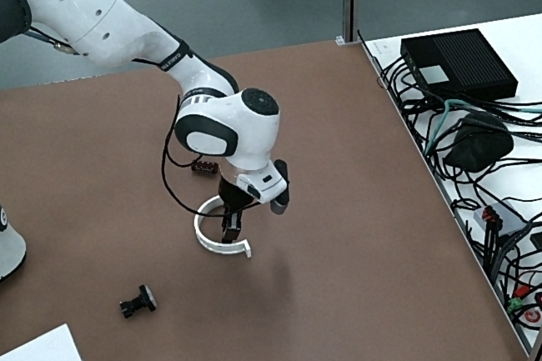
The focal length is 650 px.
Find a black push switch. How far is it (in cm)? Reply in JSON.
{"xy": [146, 299], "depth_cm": 128.4}
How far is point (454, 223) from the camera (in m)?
1.443
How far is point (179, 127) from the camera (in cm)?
112.5
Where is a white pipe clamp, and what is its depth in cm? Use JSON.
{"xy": [224, 251], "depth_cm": 140.3}
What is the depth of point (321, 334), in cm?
125.2
